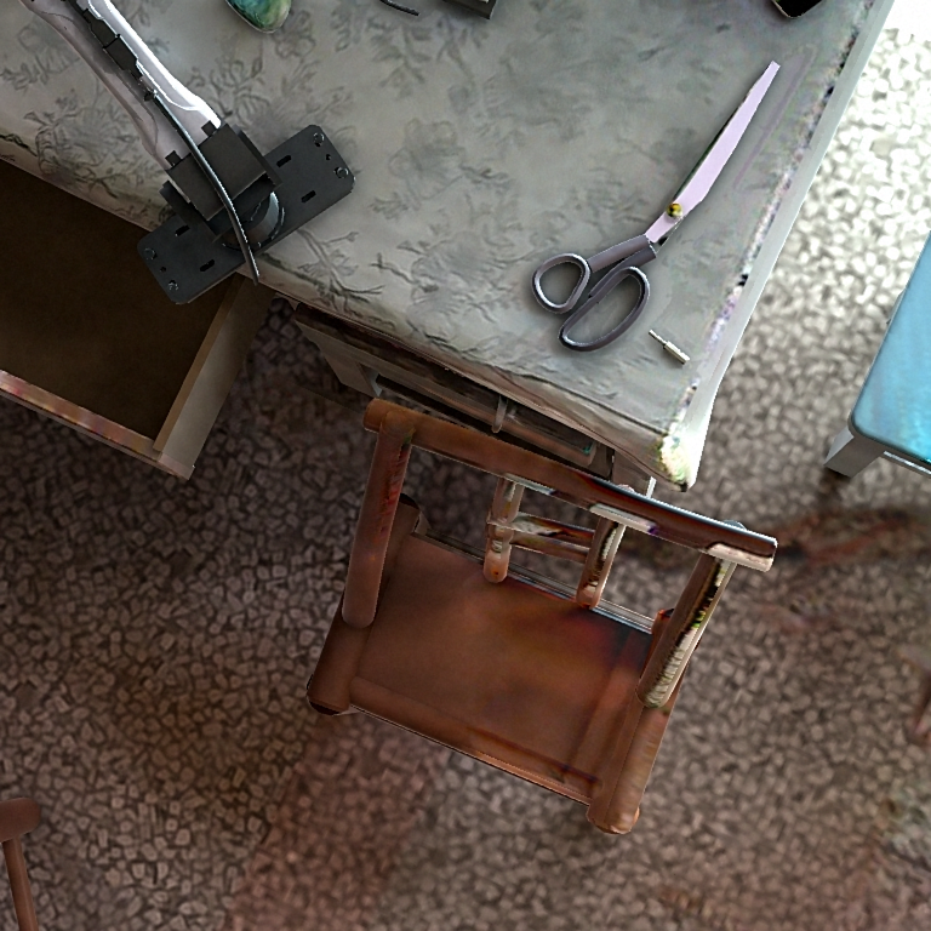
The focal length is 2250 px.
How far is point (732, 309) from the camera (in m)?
2.02
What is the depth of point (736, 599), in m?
2.85
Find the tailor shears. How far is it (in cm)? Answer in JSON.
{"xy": [697, 183], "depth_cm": 201.8}
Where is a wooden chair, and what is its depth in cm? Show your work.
Location: (575, 686)
Edge pixels: (349, 565), (682, 681)
Size in pixels = sqrt((682 - 349)^2 + (681 - 565)^2) = 353 px
Actual size: about 37.2 cm
Distance from the camera = focal length * actual size / size in pixels = 2250 * 37.2 / 353 = 237.1 cm
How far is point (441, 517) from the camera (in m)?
2.89
